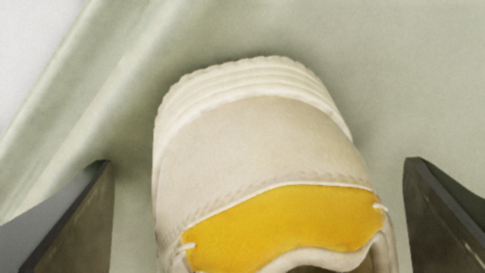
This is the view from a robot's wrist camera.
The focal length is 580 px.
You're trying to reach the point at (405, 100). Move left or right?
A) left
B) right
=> B
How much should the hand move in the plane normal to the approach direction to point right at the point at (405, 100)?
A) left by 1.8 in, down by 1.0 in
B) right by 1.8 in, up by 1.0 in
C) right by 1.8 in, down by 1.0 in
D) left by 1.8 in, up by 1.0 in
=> B
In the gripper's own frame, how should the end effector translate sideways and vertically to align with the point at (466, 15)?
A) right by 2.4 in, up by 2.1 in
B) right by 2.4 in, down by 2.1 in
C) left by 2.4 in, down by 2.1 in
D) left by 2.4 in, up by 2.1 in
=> A
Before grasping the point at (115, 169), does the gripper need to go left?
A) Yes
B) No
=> A
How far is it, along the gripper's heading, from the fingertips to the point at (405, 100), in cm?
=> 1.9 cm
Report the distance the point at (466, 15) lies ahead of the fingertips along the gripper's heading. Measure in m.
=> 0.015 m
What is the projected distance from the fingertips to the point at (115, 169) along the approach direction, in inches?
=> 0.2 in
